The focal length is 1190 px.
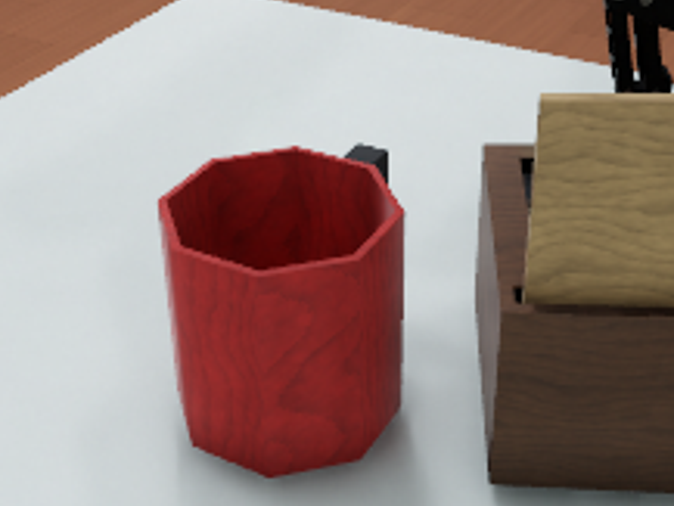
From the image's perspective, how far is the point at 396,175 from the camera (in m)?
0.680

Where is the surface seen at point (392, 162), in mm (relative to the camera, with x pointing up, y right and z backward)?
(53, 31, -692)

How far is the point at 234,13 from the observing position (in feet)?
2.906

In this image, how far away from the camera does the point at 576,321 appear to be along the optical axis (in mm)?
429

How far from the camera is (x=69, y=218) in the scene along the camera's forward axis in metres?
0.645

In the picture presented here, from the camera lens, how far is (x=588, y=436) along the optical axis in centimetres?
45.8

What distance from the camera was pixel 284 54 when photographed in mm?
822

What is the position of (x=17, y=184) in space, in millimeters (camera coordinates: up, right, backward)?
(40, -186, -677)

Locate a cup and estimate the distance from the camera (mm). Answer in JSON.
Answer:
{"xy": [259, 262], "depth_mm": 528}

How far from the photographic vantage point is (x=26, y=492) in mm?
473

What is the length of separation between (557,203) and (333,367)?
107 millimetres

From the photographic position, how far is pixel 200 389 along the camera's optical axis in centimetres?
47.2
